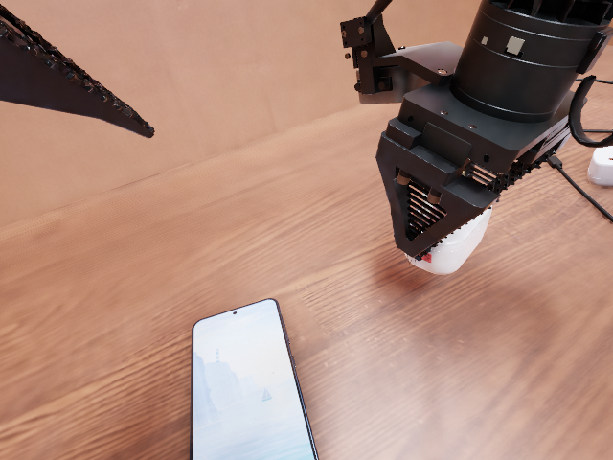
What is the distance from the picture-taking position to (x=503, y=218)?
1.234 ft

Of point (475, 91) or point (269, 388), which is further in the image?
point (269, 388)

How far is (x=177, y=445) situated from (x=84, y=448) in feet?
0.216

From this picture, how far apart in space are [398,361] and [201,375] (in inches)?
5.64

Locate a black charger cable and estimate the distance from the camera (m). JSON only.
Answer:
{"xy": [561, 172], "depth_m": 0.421}

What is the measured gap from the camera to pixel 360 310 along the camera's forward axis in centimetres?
30.7

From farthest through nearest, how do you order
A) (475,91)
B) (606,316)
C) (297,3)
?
(297,3), (606,316), (475,91)

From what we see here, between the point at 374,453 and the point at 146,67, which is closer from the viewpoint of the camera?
the point at 374,453

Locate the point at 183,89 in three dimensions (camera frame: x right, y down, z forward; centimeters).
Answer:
(-19.0, -21.7, 57.4)

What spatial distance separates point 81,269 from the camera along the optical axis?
0.420 metres

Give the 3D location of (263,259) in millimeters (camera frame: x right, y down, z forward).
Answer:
(-44, 30, 383)

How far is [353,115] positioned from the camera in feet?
2.256

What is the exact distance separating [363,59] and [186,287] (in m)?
0.261

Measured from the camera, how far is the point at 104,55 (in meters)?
0.510

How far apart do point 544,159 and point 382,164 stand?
11.1 centimetres

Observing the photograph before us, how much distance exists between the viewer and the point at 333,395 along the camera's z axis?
0.251 metres

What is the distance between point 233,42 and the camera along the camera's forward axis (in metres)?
0.578

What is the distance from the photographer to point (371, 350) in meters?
0.275
